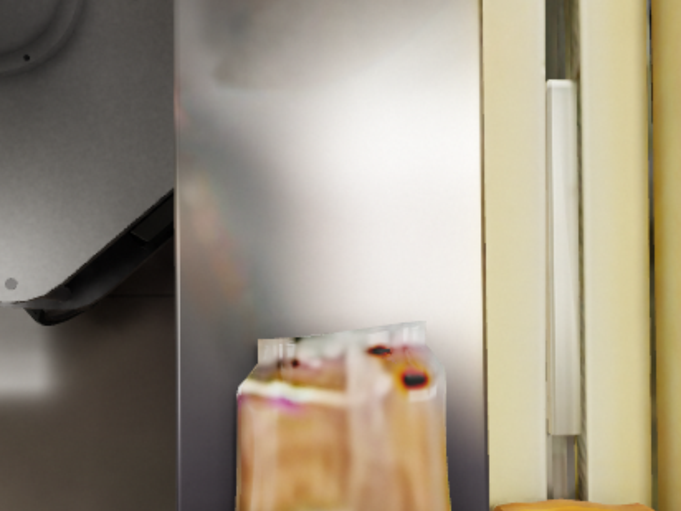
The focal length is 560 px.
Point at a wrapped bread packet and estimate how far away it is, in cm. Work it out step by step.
Location: (301, 420)
Endpoints: (236, 503), (449, 490)
Size in the image = sqrt((449 - 236)**2 + (503 - 490)**2) = 213 px
Physical size ~ 7.0 cm
Distance = focal length * physical size / size in the image = 560 * 7.0 / 213 = 18.4 cm
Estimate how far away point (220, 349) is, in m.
0.20
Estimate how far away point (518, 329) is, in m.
0.25
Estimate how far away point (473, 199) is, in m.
0.21
